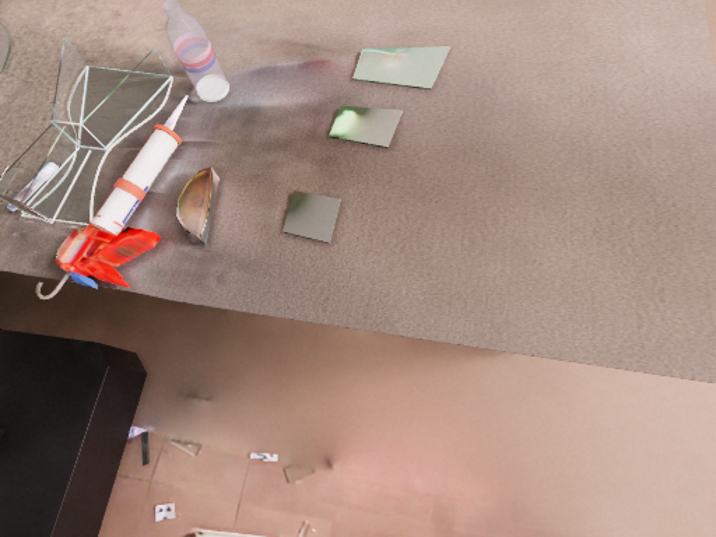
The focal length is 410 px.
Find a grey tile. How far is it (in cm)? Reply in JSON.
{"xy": [299, 223], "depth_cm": 73.1}
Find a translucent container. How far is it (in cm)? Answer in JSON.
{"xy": [193, 53], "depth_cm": 73.3}
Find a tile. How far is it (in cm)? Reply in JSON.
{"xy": [355, 126], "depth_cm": 79.9}
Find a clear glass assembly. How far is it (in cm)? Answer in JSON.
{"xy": [65, 174], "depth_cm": 76.0}
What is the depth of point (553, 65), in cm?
83.5
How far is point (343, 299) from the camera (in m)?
0.683
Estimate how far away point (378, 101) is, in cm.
82.5
